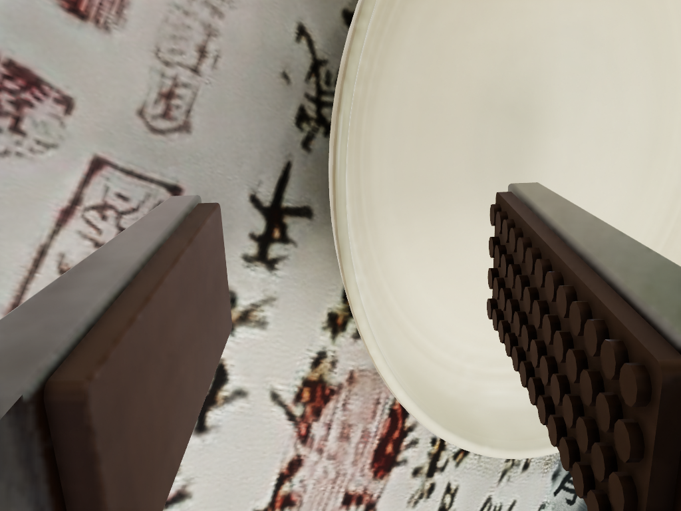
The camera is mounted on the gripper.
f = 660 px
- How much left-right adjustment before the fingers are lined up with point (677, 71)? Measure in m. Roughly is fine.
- 0.12 metres to the right to line up with point (677, 71).
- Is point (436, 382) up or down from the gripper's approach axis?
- For pointing at point (436, 382), the required vertical shift in the end effector's frame is down.
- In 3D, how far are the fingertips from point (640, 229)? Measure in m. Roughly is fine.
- Distance is 0.19 metres.
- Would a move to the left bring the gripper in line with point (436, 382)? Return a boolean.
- False
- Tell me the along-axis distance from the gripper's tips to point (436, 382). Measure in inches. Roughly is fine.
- I'd say 3 inches.
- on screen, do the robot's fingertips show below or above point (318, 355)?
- The robot's fingertips appear above point (318, 355) in the photo.
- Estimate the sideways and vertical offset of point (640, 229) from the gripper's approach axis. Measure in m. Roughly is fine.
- The in-plane displacement from the gripper axis to point (640, 229) amounts to 0.11 metres to the right and 0.04 metres down.
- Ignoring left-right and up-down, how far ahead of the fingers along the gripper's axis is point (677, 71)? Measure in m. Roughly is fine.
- Roughly 0.15 metres ahead of the tips.
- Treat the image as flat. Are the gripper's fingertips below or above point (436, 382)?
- In the image, the gripper's fingertips are above point (436, 382).
